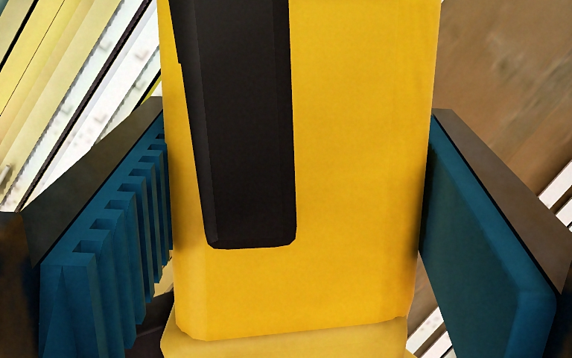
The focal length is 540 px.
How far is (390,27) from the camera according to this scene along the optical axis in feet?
0.197

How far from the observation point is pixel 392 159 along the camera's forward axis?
67 millimetres

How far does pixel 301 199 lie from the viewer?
0.069 meters

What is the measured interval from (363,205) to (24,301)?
0.041 meters

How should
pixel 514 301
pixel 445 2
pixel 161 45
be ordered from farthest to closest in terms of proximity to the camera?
pixel 445 2 → pixel 161 45 → pixel 514 301

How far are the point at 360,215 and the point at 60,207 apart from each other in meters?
0.036

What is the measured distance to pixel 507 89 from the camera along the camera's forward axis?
17.7 centimetres

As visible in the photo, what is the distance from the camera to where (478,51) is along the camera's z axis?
0.172 meters

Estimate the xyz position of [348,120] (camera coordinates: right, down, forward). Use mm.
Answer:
(8, -7, 65)

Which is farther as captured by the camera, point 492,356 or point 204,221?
point 204,221

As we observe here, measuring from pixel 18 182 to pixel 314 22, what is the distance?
164mm

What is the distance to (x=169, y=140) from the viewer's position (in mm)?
69

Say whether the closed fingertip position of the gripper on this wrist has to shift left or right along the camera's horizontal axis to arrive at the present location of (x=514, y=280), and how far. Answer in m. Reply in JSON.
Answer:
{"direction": "right", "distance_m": 0.017}

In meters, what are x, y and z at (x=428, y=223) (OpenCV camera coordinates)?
(0.019, 0.006, 0.073)

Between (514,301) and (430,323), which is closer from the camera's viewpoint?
(514,301)

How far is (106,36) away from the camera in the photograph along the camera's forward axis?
6.59 inches

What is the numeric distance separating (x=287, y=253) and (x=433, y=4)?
36mm

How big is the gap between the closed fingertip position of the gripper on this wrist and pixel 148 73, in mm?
98

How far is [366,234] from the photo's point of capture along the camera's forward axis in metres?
0.071

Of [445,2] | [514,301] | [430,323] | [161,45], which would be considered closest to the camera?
[514,301]

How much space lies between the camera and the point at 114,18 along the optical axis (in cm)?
16.5

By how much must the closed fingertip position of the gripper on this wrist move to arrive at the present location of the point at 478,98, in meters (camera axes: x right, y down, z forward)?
(0.062, -0.022, 0.087)

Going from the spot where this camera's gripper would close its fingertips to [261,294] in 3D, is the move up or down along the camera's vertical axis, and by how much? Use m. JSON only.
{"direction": "down", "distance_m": 0.021}

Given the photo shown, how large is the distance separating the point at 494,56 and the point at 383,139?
125mm

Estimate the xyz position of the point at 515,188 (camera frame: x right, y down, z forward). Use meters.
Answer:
(0.026, 0.001, 0.060)

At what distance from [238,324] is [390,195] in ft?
0.095
